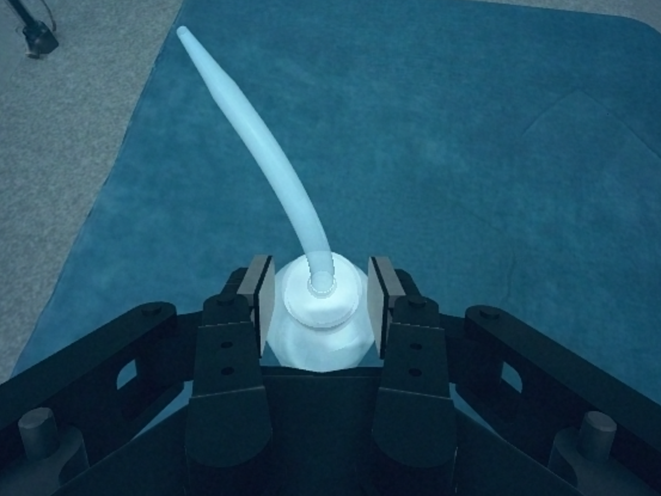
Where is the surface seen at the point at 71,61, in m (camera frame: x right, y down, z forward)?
(-0.946, -0.680, 1.488)

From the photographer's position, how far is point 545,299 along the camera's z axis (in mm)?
411

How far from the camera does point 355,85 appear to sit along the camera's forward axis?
51.3cm

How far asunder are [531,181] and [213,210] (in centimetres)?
35.6

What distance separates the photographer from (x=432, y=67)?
52.9cm

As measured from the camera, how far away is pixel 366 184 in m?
0.457

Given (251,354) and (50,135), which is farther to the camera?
(50,135)

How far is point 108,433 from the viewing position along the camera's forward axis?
0.090 metres

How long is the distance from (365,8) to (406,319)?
0.580 m

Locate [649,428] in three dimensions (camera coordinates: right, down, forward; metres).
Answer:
(0.055, 0.031, 0.071)

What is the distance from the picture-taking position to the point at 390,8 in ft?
1.866

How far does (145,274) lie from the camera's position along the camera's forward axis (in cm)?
40.9

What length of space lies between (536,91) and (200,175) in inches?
16.72

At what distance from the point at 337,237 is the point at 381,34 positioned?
0.306m

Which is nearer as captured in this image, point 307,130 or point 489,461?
point 489,461

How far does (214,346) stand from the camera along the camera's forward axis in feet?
0.273

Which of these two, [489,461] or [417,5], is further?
[417,5]
